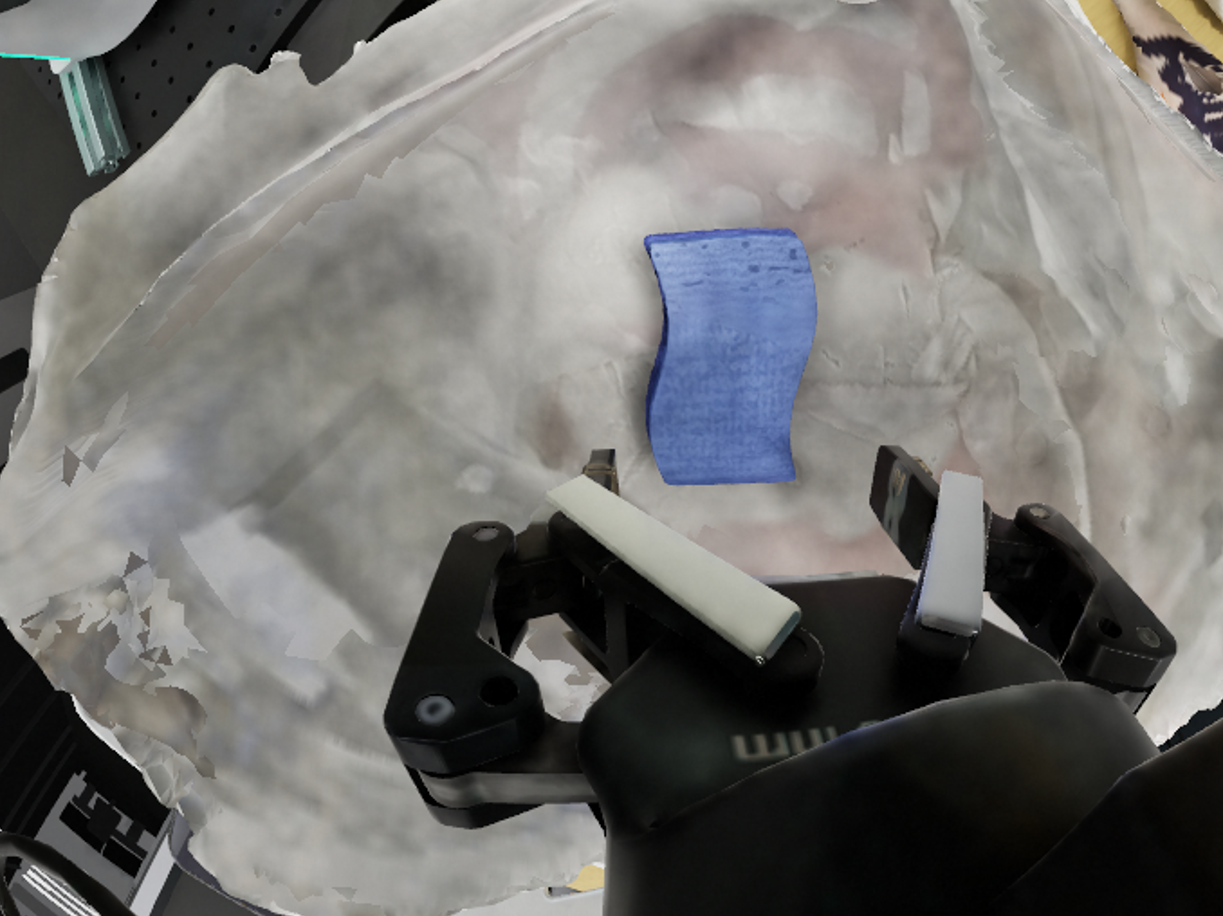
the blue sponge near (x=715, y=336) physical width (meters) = 0.06
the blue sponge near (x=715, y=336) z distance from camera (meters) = 0.21
